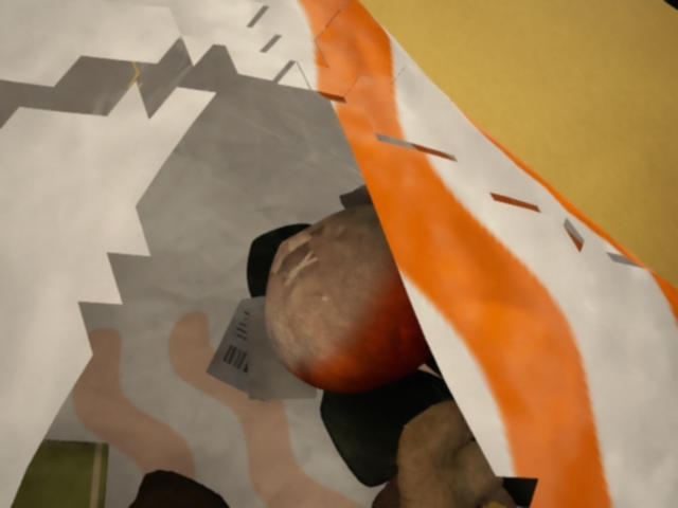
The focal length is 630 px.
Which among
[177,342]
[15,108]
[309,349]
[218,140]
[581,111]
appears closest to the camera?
[15,108]

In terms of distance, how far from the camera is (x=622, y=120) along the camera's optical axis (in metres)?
0.529

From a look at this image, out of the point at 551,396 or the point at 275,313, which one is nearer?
the point at 551,396

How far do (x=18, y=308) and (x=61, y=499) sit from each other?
153 mm

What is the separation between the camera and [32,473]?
0.688 ft

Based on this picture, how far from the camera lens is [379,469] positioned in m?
0.261

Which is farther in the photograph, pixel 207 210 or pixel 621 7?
pixel 621 7

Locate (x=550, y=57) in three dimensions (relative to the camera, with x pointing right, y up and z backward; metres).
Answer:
(0.202, 0.188, -0.597)

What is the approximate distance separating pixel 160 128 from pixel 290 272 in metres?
0.144

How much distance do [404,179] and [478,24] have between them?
1.891 feet

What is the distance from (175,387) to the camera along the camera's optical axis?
28.4 cm

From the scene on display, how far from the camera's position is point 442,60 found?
1.846 ft

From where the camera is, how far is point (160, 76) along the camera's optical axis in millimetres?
252

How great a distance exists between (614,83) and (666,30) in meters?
0.175

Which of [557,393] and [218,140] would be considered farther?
[218,140]

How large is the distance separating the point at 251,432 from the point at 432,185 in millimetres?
193

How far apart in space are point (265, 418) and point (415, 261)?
0.193 m

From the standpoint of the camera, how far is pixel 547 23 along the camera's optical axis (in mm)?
655

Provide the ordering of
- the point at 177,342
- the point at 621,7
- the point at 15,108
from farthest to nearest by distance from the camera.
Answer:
the point at 621,7
the point at 177,342
the point at 15,108

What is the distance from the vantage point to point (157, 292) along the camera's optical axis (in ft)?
1.057

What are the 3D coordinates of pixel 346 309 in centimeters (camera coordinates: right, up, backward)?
(0.3, -2.0, -22.4)

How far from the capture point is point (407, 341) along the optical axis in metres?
0.227

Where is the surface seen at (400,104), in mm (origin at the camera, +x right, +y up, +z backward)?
(12, 29, -123)
